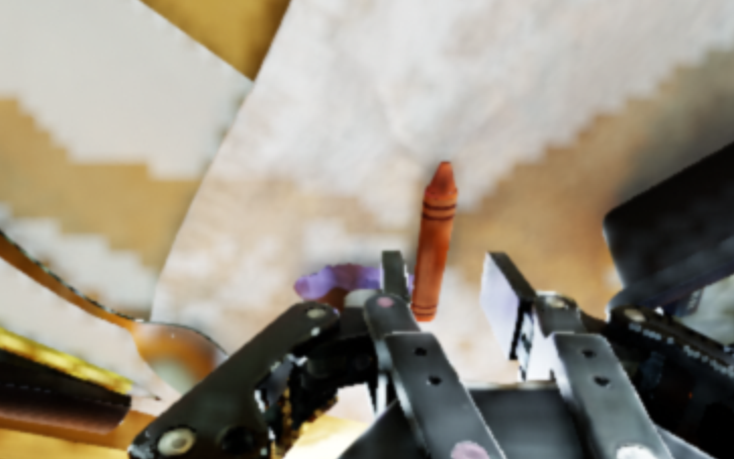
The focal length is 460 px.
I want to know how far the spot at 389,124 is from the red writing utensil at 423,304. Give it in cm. Around 8.6 cm, point to point.
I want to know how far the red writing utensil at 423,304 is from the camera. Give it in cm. 20.3 cm, roughly.
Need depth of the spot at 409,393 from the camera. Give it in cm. Estimated at 8.1 cm.
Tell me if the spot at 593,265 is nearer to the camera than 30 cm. Yep.
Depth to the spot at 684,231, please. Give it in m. The depth is 0.148 m.
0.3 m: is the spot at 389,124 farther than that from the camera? Nope.
